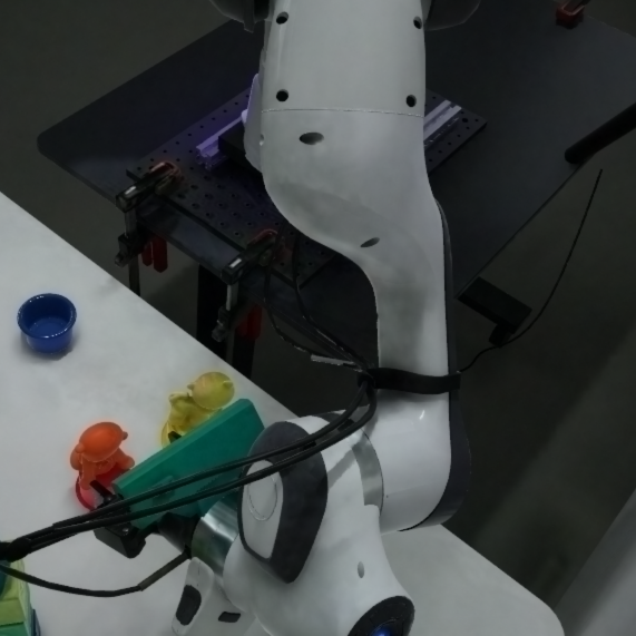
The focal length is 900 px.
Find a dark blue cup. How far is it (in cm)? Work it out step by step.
Location: (50, 335)
Opposite edges: (36, 295), (63, 349)
Size in the image = sqrt((63 - 36)^2 + (349 - 295)^2) = 60 px
Actual size: about 7.9 cm
Distance = focal length * actual size / size in the image = 900 * 7.9 / 60 = 118.5 cm
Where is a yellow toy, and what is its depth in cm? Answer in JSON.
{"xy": [204, 407], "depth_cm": 102.0}
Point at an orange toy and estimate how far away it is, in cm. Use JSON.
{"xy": [90, 448], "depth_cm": 95.4}
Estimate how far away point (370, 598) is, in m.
0.60
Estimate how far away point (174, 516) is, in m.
0.75
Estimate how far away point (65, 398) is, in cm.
112.8
